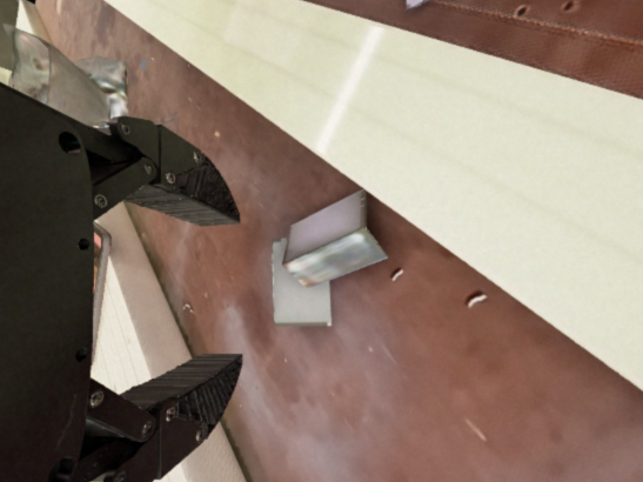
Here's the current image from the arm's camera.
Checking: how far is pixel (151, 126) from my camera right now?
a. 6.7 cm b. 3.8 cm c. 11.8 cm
c.

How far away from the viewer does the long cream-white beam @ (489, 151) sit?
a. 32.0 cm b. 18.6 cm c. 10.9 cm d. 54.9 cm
c.

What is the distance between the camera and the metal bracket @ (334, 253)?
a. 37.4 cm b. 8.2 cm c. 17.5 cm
c.

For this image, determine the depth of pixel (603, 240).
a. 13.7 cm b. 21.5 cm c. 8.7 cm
c.

